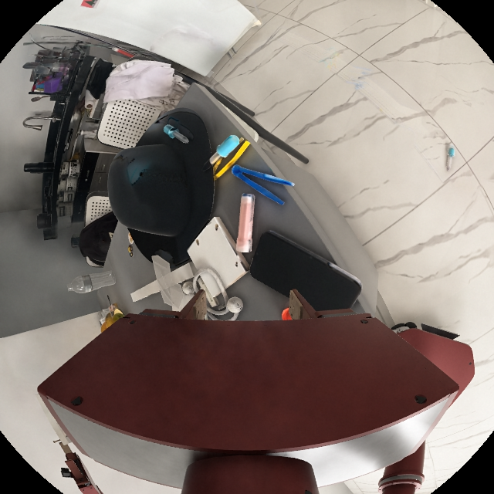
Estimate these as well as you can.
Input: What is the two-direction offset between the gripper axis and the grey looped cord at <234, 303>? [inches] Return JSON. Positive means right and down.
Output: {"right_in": -0.9, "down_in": 2.5}
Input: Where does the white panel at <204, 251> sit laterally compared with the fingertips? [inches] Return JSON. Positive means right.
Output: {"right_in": -3.2}
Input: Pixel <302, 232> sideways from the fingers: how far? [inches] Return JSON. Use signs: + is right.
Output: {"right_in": 3.0}
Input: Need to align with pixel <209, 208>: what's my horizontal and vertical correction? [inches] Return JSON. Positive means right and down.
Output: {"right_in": -2.7, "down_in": -3.9}
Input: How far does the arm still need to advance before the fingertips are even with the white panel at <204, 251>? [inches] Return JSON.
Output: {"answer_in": 8.0}
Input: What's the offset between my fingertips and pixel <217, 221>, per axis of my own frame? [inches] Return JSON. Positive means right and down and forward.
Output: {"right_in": -2.0, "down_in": -2.8, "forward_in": 7.2}
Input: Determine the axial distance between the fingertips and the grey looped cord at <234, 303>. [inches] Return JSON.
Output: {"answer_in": 6.1}
